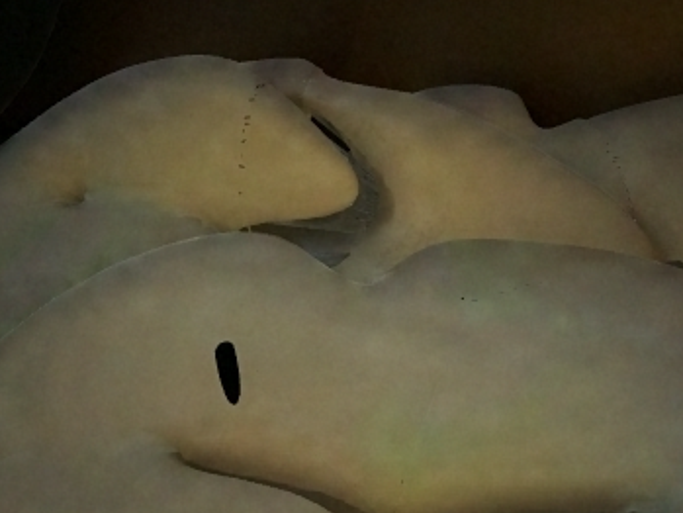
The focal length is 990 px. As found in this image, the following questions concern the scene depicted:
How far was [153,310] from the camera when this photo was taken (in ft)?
0.629

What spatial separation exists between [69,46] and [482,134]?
0.588ft

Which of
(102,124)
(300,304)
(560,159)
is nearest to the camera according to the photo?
(300,304)

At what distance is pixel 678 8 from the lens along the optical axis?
11.30 inches

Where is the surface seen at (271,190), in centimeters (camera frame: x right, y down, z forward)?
(-1.7, -1.6, 24.1)

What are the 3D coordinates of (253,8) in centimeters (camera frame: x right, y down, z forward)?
(-2.9, -8.2, 32.7)

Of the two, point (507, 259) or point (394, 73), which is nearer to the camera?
point (507, 259)

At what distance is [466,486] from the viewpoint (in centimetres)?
16.5

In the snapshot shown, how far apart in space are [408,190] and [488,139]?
0.079 ft

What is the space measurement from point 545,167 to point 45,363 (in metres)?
0.129

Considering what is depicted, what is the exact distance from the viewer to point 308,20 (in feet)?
1.066

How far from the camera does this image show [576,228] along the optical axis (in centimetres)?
24.0

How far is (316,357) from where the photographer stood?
0.181m

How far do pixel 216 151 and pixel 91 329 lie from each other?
0.067 meters

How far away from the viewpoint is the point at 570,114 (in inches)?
12.77

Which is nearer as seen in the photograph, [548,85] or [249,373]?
[249,373]

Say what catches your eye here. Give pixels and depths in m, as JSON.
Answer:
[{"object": "crumpled cloth", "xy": [96, 194], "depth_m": 0.259}]

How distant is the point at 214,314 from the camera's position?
18.9cm
